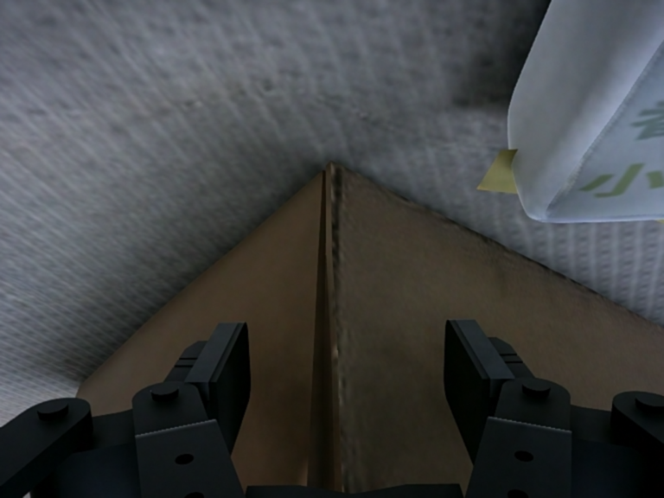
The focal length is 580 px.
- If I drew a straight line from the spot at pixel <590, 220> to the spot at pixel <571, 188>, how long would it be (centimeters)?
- I'd say 1.6 centimeters.
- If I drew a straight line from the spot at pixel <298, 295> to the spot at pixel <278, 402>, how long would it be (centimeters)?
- I'd say 3.0 centimeters.
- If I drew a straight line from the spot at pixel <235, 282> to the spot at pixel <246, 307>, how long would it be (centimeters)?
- I'd say 1.9 centimeters.
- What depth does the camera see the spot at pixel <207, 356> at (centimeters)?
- Somewhere near 12.8 centimeters.
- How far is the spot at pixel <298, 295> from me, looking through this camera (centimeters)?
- Roughly 16.4 centimeters from the viewpoint.
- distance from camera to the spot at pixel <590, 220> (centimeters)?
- About 12.8 centimeters from the camera.
